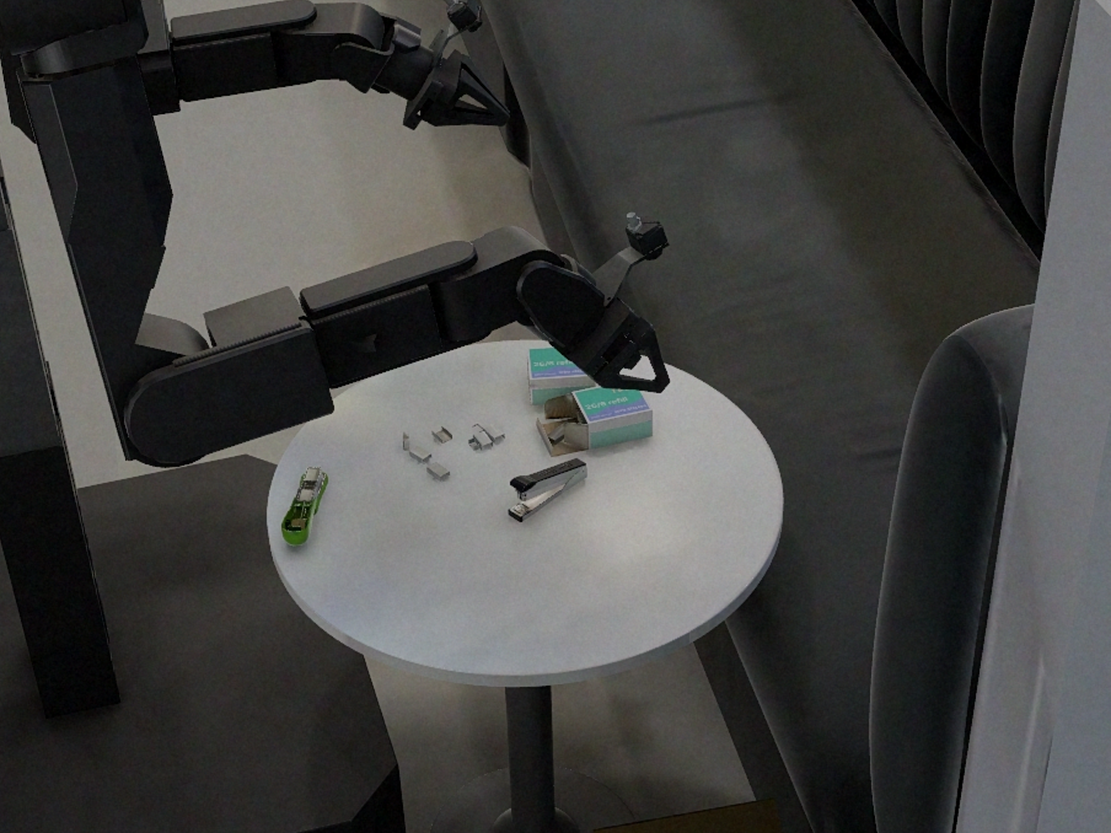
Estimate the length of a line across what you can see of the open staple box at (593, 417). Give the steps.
Real span ≈ 11.5 cm
Edges: (537, 429), (651, 406)
Span in the image = √((651 − 537)² + (429 − 406)²) = 116 px
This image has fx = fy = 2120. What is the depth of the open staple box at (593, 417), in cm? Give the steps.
Depth = focal length × real span ÷ span in the image = 2120 × 11.5 ÷ 116 = 210.2 cm
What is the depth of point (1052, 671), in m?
1.378
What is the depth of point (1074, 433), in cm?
128.2
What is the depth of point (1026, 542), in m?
1.387
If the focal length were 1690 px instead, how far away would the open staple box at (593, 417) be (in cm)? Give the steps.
Depth = focal length × real span ÷ span in the image = 1690 × 11.5 ÷ 116 = 167.5 cm
